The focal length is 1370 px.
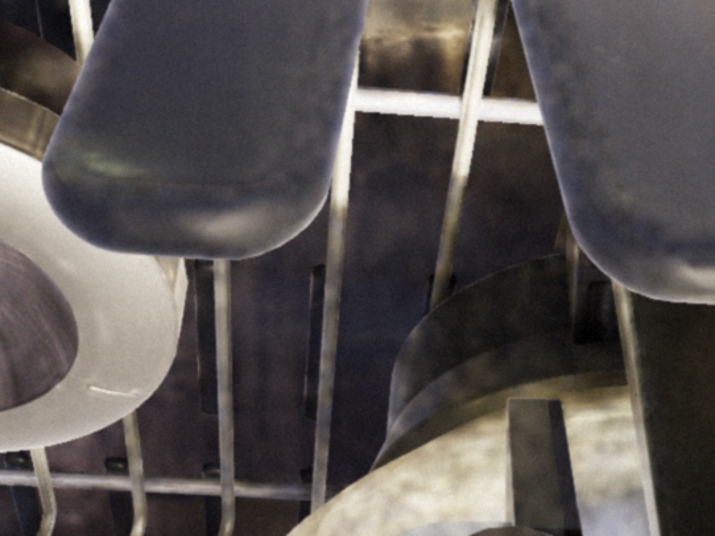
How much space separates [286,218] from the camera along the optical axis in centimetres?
12.2

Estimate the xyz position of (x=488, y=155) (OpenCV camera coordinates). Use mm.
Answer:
(31, -27, 326)

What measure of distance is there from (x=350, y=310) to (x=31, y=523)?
0.517ft

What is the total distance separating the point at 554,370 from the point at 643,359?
9.0cm

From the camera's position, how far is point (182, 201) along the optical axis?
0.389ft

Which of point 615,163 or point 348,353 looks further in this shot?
point 348,353

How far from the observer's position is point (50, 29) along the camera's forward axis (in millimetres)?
298

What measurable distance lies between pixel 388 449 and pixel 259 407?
0.147 meters

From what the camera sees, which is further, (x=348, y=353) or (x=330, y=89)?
(x=348, y=353)

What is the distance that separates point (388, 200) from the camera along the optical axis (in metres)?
0.340

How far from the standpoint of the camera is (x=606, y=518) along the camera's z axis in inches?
7.78

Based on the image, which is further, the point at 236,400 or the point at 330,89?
the point at 236,400

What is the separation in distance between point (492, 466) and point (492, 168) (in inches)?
5.11

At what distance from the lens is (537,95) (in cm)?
14.9

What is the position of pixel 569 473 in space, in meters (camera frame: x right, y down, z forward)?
(0.022, 0.021, 0.139)

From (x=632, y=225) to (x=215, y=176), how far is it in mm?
38

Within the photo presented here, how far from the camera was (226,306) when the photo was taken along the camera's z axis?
29.3cm

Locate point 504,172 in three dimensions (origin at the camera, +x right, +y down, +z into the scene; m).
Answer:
(0.036, -0.023, 0.330)

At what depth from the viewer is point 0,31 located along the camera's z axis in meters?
0.231

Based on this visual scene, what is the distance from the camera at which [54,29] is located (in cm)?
29.8

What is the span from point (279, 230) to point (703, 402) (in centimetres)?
5.9
